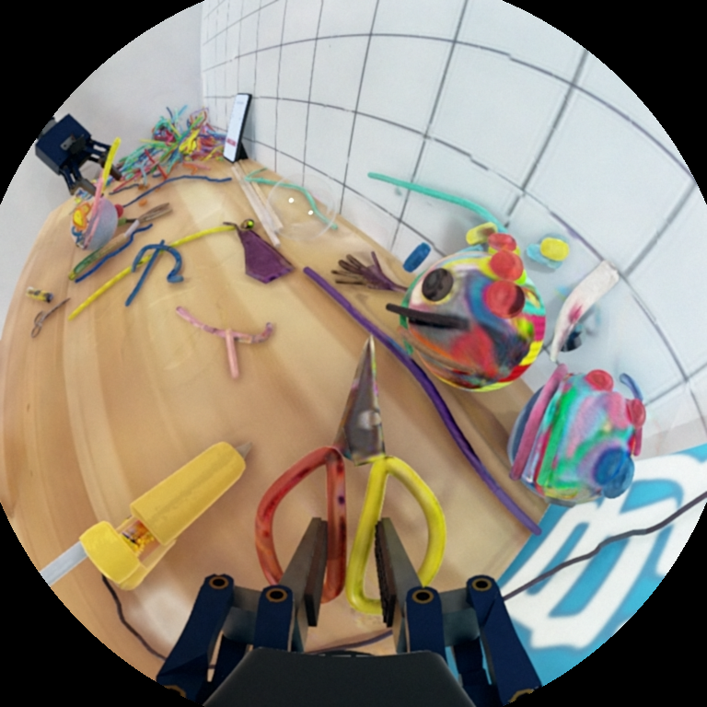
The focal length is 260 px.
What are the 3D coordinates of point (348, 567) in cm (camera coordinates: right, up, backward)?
(-0.2, -10.3, -9.8)

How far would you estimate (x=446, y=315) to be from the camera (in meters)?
0.151

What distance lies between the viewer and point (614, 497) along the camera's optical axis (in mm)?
90

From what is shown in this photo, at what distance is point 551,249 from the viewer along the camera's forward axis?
0.434ft

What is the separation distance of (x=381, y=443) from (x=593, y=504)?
0.646 ft

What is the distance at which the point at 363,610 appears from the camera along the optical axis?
0.271 feet

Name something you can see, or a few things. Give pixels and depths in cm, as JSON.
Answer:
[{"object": "yellow hot glue gun", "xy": [164, 511], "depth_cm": 8.6}, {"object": "long purple cord", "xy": [423, 378], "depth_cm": 20.8}, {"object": "phone", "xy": [241, 119], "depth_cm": 33.9}, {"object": "large scissors", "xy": [365, 420], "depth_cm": 14.1}, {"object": "colourful ball ornament", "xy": [585, 455], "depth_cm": 10.1}]

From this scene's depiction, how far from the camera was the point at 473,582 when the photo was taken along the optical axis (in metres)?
0.052

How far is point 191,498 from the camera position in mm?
102

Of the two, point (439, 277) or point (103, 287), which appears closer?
point (439, 277)

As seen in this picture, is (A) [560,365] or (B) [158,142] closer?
(A) [560,365]

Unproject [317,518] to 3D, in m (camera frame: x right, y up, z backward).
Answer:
(-0.017, -0.079, -0.109)

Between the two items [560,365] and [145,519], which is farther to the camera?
[560,365]

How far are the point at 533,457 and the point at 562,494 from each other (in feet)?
0.115

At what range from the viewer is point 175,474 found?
0.108 metres

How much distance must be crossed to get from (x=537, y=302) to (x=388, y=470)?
13.5 cm

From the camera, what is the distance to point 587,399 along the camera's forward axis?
4.34 inches
